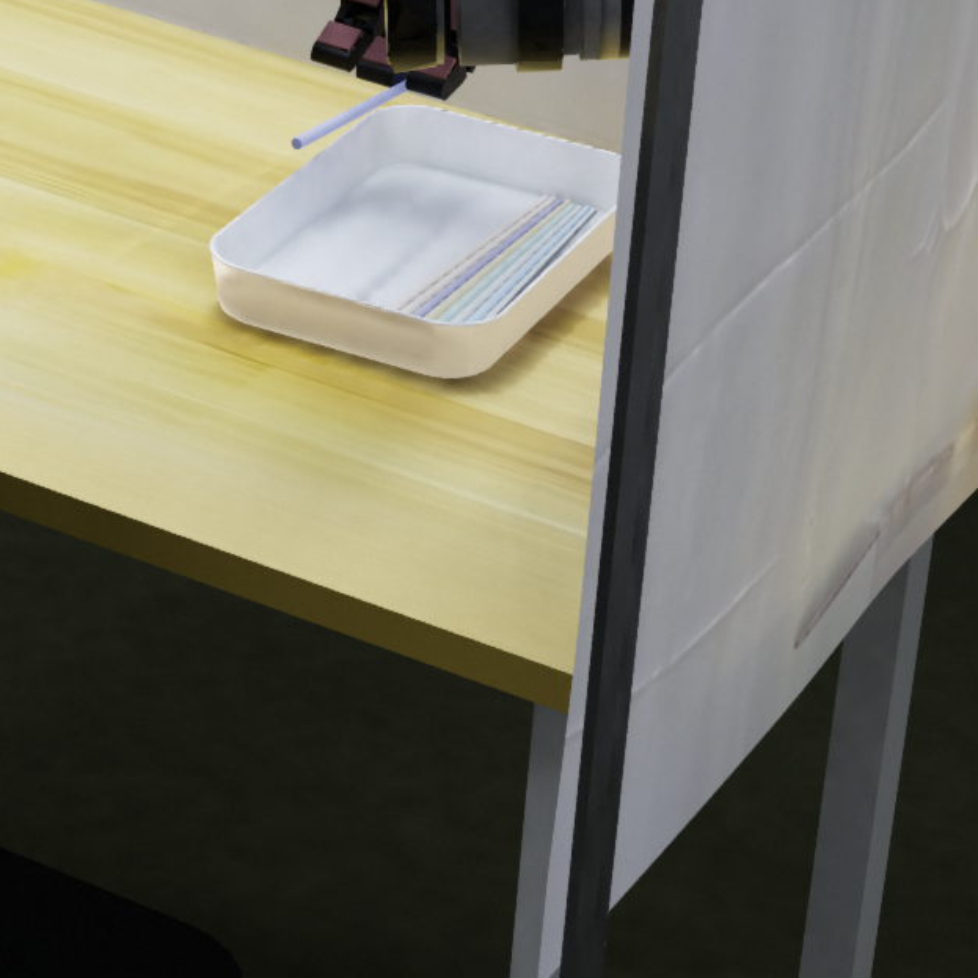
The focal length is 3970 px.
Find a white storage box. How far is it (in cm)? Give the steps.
Location: (339, 295)
Edge pixels: (260, 198), (582, 279)
Apparent span = √((582 - 260)² + (279 - 198)²) = 332 px
Physical span ≈ 20.8 cm
Depth = focal length × physical span / apparent span = 3970 × 20.8 / 332 = 248.7 cm
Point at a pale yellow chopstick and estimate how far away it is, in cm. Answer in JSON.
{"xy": [478, 277], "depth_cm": 248.1}
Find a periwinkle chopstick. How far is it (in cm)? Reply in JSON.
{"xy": [316, 134], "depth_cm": 238.9}
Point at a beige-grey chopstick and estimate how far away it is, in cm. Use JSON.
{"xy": [484, 253], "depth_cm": 251.4}
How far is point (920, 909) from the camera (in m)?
3.217
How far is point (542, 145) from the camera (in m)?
2.595
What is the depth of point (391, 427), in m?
2.321
